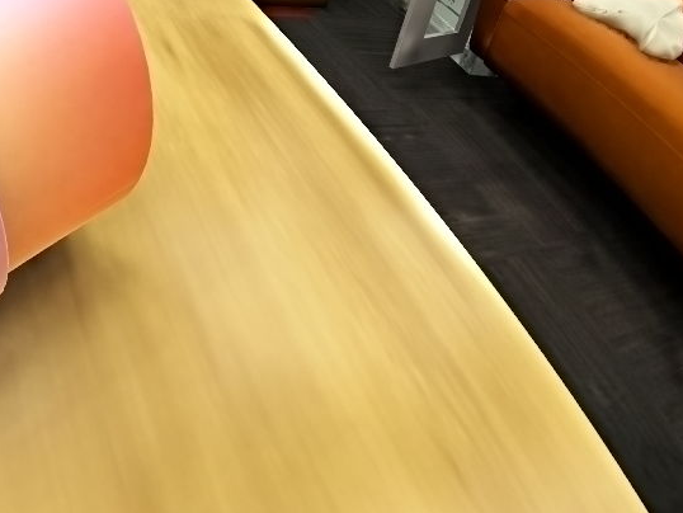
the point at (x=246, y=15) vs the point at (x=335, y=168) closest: The point at (x=335, y=168).
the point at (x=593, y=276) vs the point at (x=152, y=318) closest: The point at (x=152, y=318).
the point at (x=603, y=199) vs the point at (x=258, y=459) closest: The point at (x=258, y=459).
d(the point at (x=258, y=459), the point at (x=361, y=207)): 8 centimeters.
